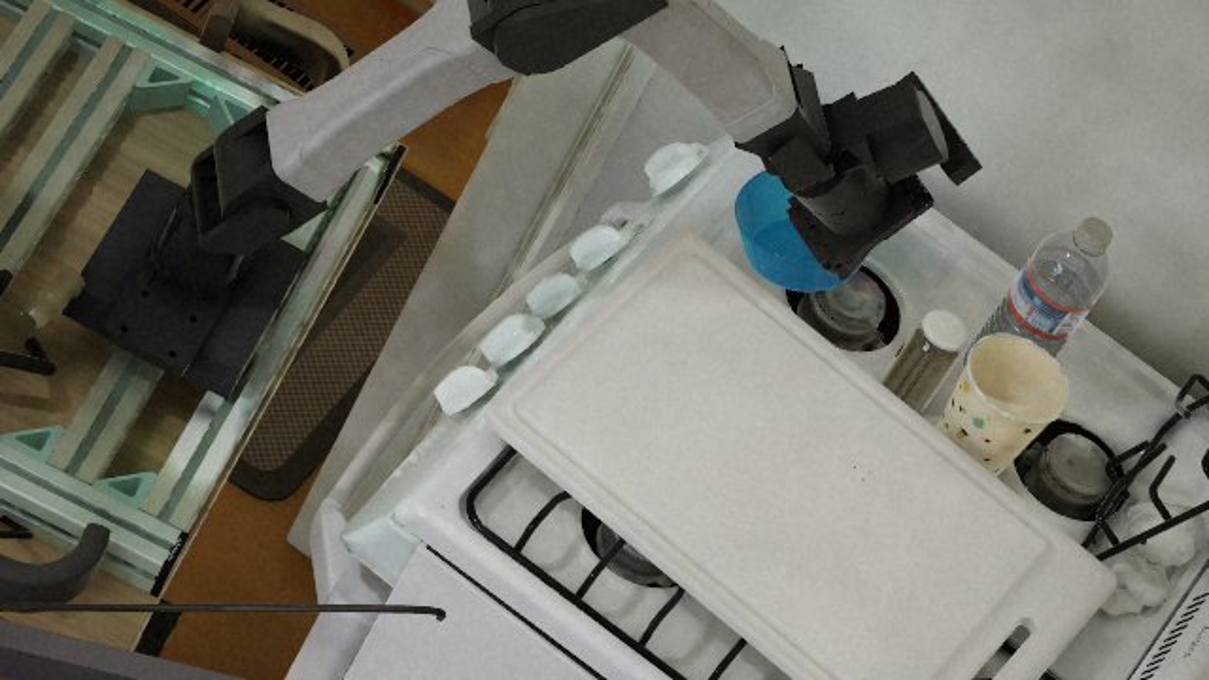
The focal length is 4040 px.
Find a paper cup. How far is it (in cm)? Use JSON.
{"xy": [998, 418], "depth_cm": 314.5}
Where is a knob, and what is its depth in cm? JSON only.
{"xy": [594, 246], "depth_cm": 328.6}
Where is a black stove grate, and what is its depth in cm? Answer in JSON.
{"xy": [1102, 526], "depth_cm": 314.9}
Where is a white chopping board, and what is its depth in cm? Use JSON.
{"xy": [656, 384], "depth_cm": 308.6}
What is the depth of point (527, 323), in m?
3.188
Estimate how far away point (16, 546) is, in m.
2.926
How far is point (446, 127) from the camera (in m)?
4.579
